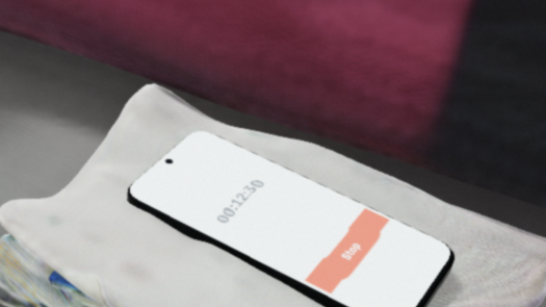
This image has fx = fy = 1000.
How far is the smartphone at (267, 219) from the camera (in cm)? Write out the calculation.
Real span ≈ 15.9 cm
Opposite edges: (152, 165), (432, 297)
Apparent span = sqrt((432 - 152)^2 + (297 - 165)^2) = 310 px
Depth = focal length * real span / apparent span = 1000 * 15.9 / 310 = 51.3 cm
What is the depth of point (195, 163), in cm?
52.1
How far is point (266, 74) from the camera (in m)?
0.60
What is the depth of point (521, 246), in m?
0.54
